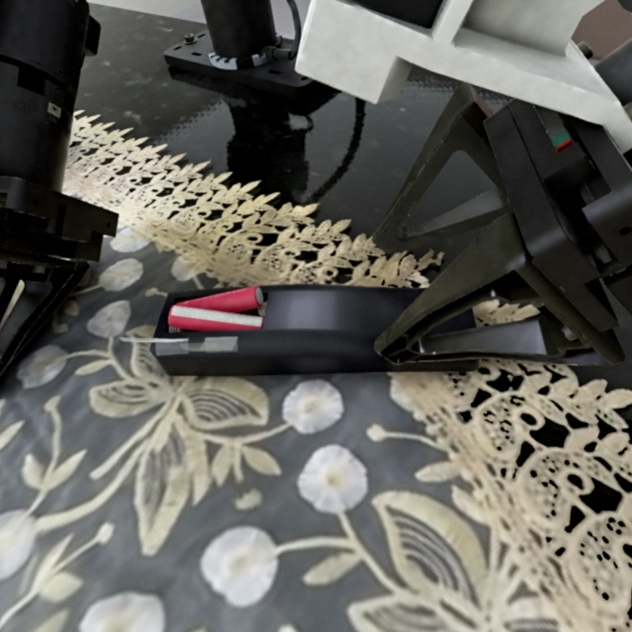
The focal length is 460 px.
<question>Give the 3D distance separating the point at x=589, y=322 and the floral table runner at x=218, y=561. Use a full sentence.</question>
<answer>The distance of the point at x=589, y=322 from the floral table runner at x=218, y=561 is about 149 millimetres.</answer>
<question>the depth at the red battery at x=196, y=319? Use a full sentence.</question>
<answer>From the lens, the red battery at x=196, y=319 is about 211 millimetres away.</answer>
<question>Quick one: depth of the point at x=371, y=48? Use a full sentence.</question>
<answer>Looking through the camera, the point at x=371, y=48 is about 114 millimetres away.</answer>
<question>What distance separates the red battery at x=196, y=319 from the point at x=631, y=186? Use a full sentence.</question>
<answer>As the crow flies, the red battery at x=196, y=319 to the point at x=631, y=186 is 167 millimetres.</answer>
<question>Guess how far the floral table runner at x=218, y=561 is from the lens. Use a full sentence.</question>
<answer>The depth of the floral table runner at x=218, y=561 is 173 millimetres.</answer>
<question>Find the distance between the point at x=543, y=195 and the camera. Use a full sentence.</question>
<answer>Measured from the camera, the point at x=543, y=195 is 121 millimetres away.</answer>
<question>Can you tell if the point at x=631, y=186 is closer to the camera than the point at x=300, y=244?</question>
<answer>Yes</answer>
